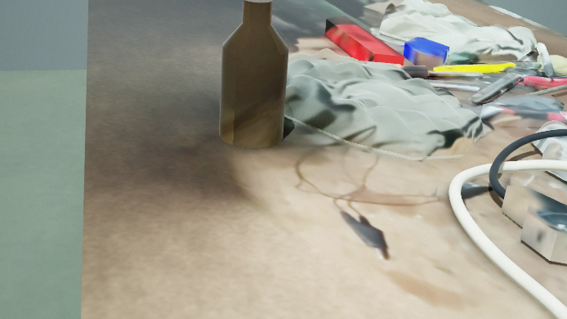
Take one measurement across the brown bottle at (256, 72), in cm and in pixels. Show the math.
Actual size: about 5.5 cm
Edge pixels: (221, 71), (287, 73)
Apparent size = sqrt((287 - 221)^2 + (73 - 71)^2) = 66 px
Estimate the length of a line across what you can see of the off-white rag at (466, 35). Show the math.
Actual size: about 21.7 cm
Edge pixels: (384, 12), (527, 53)
Apparent size = sqrt((527 - 384)^2 + (53 - 12)^2) = 149 px
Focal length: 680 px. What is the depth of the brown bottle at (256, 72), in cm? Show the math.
Depth = focal length * actual size / apparent size = 680 * 5.5 / 66 = 56.7 cm
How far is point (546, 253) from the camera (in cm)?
43.4
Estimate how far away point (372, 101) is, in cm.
62.9
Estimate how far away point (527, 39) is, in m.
0.905
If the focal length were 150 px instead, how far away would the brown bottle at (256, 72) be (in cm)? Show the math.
Depth = focal length * actual size / apparent size = 150 * 5.5 / 66 = 12.5 cm
